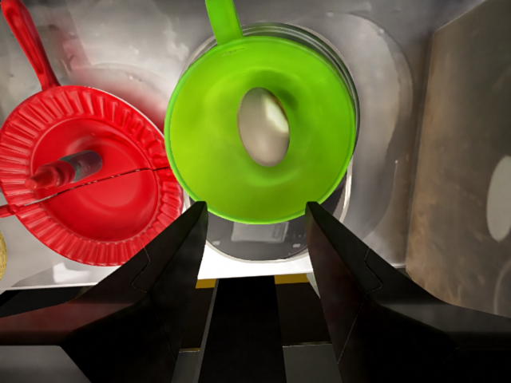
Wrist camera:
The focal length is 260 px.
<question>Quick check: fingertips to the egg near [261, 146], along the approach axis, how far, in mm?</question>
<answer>72 millimetres</answer>
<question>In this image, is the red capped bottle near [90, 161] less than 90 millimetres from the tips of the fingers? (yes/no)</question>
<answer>no</answer>
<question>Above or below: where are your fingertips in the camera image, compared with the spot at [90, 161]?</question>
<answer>below</answer>
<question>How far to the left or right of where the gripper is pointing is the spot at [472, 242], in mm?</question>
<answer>153 millimetres to the right</answer>
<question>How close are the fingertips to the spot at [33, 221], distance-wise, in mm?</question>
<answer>247 millimetres</answer>
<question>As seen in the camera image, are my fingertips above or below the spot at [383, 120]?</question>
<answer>below</answer>
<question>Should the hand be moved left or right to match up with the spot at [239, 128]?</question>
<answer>left</answer>
